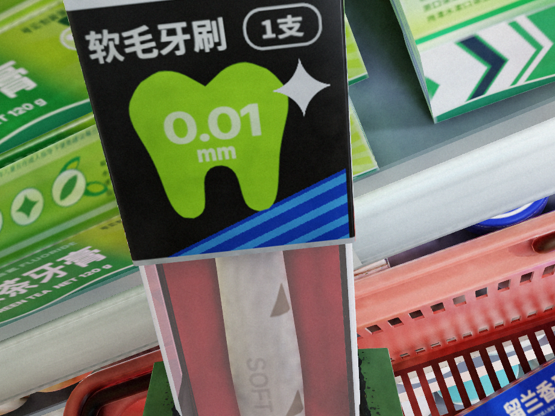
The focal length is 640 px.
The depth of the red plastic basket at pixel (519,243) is 37.5 cm.
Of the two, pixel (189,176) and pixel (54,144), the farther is pixel (54,144).
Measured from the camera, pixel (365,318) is 39.0 cm away.
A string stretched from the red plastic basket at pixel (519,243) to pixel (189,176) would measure 31.4 cm.
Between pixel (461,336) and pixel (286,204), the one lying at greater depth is pixel (461,336).
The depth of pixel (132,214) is 10.7 cm.
